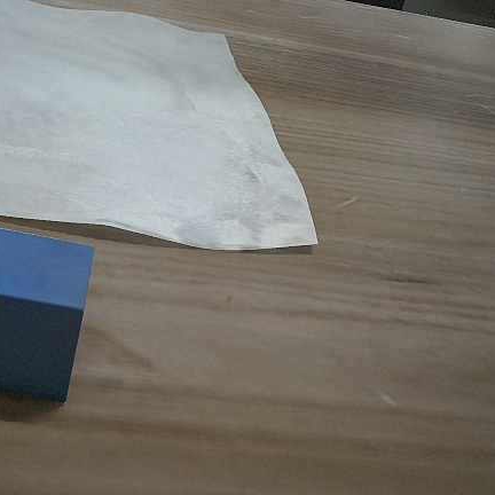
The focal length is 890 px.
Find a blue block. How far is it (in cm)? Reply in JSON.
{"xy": [13, 309], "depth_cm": 17.9}
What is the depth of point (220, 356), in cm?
21.7
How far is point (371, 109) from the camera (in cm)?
39.4
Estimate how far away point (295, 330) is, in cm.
23.3
